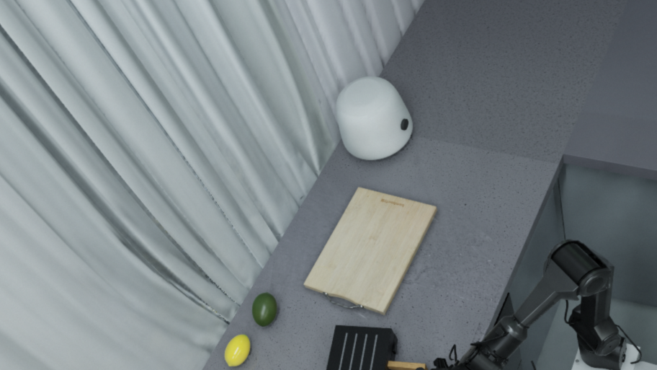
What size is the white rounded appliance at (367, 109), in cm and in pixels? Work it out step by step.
Physical size ≈ 22.9 cm
Endpoints: (353, 81), (390, 155)
Apparent size = sqrt((390 - 353)^2 + (155 - 81)^2) = 83 px
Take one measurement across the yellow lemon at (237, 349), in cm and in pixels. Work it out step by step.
Physical size ≈ 7.2 cm
Endpoints: (237, 335), (237, 365)
Apparent size = 365 - 335 = 30 px
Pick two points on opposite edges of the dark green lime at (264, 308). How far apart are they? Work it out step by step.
Physical size ≈ 8.6 cm
Endpoints: (264, 292), (264, 326)
Apparent size = 326 - 292 = 34 px
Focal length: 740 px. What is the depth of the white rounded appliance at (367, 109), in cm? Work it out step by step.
Depth = focal length * physical size / apparent size = 740 * 22.9 / 83 = 204.2 cm
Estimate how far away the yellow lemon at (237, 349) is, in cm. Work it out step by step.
Depth = focal length * physical size / apparent size = 740 * 7.2 / 30 = 177.6 cm
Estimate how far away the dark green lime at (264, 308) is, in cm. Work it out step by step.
Depth = focal length * physical size / apparent size = 740 * 8.6 / 34 = 187.2 cm
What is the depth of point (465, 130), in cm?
204.6
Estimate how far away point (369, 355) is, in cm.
166.5
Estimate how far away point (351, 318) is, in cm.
181.1
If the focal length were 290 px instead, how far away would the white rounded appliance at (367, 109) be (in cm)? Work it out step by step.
Depth = focal length * physical size / apparent size = 290 * 22.9 / 83 = 80.0 cm
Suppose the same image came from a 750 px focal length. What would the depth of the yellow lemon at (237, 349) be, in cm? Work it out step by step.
Depth = focal length * physical size / apparent size = 750 * 7.2 / 30 = 180.0 cm
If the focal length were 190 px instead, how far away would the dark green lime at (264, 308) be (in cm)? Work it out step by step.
Depth = focal length * physical size / apparent size = 190 * 8.6 / 34 = 48.1 cm
